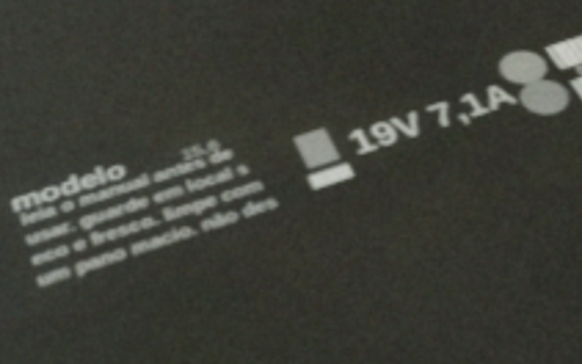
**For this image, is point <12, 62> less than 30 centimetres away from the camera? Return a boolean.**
True

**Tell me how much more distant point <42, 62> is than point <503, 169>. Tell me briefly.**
by 2.1 centimetres

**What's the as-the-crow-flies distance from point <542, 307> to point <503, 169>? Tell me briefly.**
Around 2.0 centimetres.

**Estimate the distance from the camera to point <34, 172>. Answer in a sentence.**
I'd estimate 14.1 centimetres.

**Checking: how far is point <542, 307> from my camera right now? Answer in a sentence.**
That's 12.1 centimetres.

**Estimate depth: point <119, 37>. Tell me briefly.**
Roughly 15.6 centimetres.

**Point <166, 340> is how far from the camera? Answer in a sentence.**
The camera is 12.3 centimetres from point <166, 340>.

